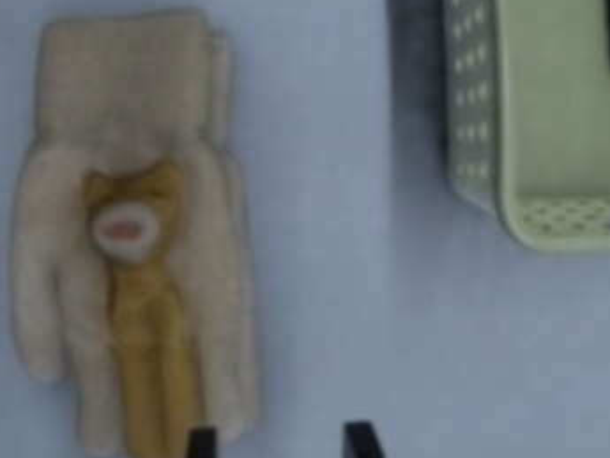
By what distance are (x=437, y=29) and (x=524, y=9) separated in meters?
0.046

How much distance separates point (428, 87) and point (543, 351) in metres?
0.141

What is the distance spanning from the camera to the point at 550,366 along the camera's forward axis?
0.922 feet

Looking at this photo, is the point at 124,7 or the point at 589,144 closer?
the point at 124,7

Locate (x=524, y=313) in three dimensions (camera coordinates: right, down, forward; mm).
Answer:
(108, 42, 276)

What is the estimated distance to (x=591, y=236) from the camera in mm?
189

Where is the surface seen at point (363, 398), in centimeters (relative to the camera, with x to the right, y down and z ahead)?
(2.9, 8.1, 27.5)

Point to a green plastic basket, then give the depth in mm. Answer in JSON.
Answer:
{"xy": [536, 43], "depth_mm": 261}

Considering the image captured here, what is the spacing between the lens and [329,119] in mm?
260

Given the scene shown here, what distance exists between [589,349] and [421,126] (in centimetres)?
14.6

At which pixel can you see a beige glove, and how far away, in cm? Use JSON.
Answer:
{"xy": [165, 308], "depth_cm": 22.0}

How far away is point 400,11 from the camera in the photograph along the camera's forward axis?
0.842ft

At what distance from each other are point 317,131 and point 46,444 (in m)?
0.204

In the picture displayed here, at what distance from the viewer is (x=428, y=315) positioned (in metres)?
0.273

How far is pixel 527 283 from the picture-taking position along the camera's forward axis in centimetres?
27.5

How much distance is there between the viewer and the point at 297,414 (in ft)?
0.897

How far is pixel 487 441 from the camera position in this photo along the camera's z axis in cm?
28.3
